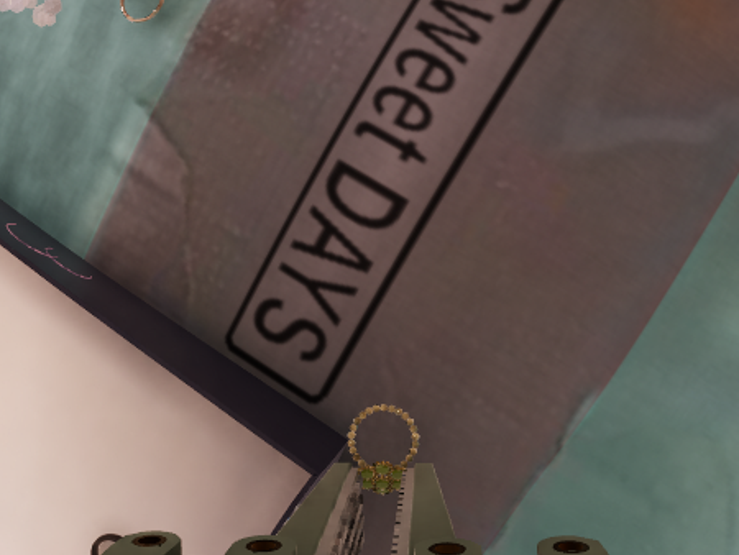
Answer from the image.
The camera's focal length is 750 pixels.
measured depth of pixel (81, 317) = 25.9 cm.
estimated depth of pixel (117, 454) = 26.0 cm.
pixel (86, 298) depth estimate = 22.8 cm.
pixel (50, 498) distance from pixel (86, 298) = 9.8 cm.
